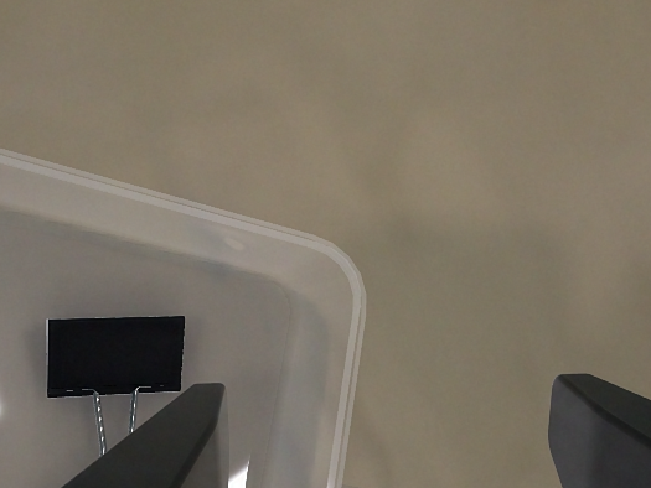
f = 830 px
Q: How far does the large black binder clip seen at (141, 363) lie from the point of view of this shot, in cm? No need to be exact.
A: 20 centimetres.
Q: Is the surface at (494, 138) in excess of 40 centimetres from the lens? Answer yes or no.
A: No.
Q: Depth estimate for the surface at (146, 47), please. (Unit: cm) No need to be exact.
A: 23 centimetres.
Q: If you measured straight from the surface at (556, 149) to the large black binder clip seen at (141, 363) with a ruler, what would you get, in cm? No need to be exact.
A: 15 centimetres.
Q: Work out how far the surface at (494, 138) is from the surface at (146, 47). (Unit: cm) No need to be exact.
A: 11 centimetres.
